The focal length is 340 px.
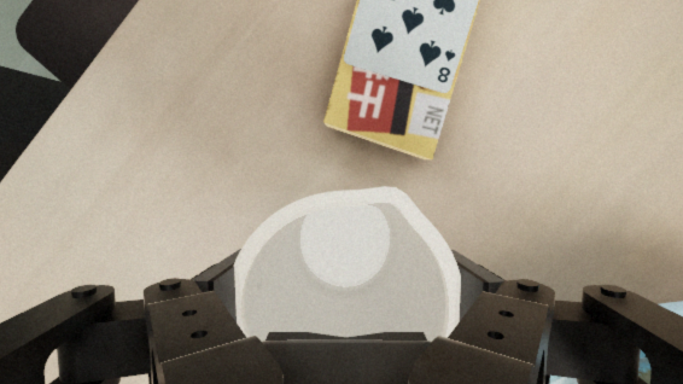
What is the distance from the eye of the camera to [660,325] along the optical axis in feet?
0.22

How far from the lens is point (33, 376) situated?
0.207 feet

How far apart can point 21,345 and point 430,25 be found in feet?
0.61

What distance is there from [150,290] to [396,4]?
0.17 m

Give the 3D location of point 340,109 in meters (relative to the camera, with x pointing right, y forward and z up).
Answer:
(0.000, 0.179, 0.044)

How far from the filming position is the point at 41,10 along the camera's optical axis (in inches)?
29.94

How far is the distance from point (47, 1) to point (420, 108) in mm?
971

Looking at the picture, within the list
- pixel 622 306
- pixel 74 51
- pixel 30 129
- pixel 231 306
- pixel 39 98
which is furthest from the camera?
pixel 74 51

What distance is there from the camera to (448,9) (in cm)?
17.0

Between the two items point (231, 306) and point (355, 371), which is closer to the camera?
point (355, 371)

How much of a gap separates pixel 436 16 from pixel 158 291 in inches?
6.69

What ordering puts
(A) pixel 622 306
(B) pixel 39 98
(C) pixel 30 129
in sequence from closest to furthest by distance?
(A) pixel 622 306, (C) pixel 30 129, (B) pixel 39 98

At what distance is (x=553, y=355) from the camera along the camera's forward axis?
3.16 inches

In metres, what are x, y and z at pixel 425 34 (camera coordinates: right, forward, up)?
(0.043, 0.172, 0.080)

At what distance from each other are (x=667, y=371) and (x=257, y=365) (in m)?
0.07

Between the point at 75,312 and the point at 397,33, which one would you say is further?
the point at 397,33

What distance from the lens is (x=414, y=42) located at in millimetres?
173

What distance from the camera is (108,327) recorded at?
80mm

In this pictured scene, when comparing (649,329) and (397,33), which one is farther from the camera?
(397,33)

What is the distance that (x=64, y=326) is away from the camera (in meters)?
0.07

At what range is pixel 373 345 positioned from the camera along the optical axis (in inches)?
2.42

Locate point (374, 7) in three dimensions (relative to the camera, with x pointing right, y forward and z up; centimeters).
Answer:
(1.7, 17.2, 9.3)

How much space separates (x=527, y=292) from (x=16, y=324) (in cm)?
11.1
